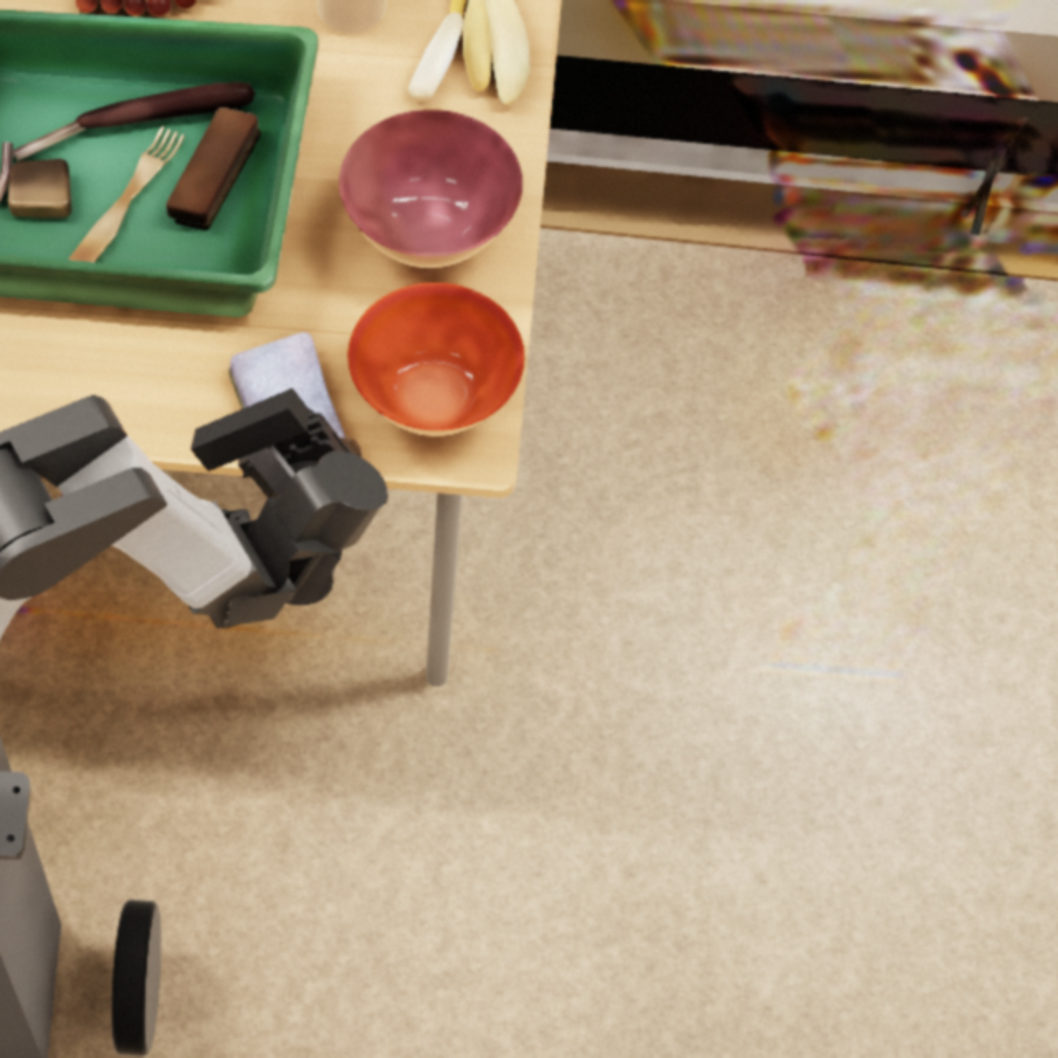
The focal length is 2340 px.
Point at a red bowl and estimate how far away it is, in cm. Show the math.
Position in the image: (428, 371)
Endpoints: (378, 299), (492, 413)
Span in pixels = √((492 - 378)² + (413 - 299)²) = 161 px
Physical span ≈ 13.5 cm
Distance from the camera = focal length · physical span / span in pixels = 2340 · 13.5 / 161 = 196.2 cm
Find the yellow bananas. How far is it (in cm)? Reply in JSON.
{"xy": [511, 65], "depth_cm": 209.6}
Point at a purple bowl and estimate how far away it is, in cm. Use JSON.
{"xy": [450, 212], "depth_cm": 205.1}
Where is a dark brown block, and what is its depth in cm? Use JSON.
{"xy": [205, 162], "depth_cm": 206.0}
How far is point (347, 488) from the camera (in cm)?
171.5
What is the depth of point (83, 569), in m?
2.417
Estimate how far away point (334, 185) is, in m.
2.078
